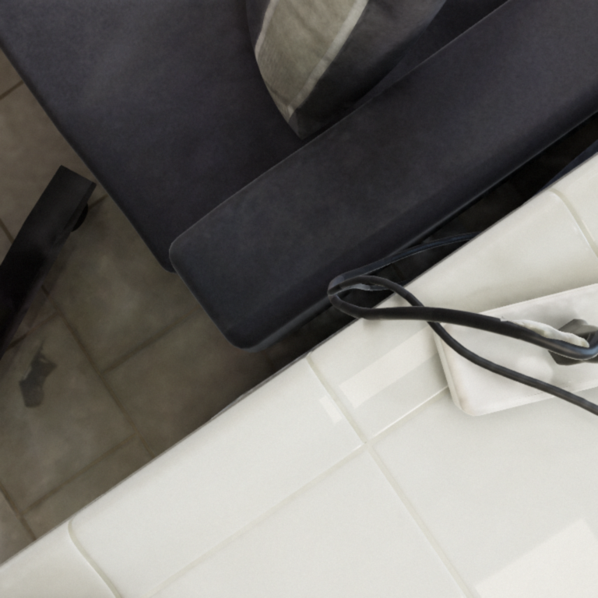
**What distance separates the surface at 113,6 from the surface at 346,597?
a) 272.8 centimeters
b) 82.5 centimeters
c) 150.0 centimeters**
b)

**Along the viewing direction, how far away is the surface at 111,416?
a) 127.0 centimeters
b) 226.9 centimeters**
a)

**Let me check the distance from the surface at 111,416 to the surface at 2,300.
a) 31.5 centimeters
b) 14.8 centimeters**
a)

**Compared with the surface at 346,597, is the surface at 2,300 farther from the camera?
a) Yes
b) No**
a)

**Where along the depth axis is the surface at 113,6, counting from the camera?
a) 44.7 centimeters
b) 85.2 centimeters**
b)

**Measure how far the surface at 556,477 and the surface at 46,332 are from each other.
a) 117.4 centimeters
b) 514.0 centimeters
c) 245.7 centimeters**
a)

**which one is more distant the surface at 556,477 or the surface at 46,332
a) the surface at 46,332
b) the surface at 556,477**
a)

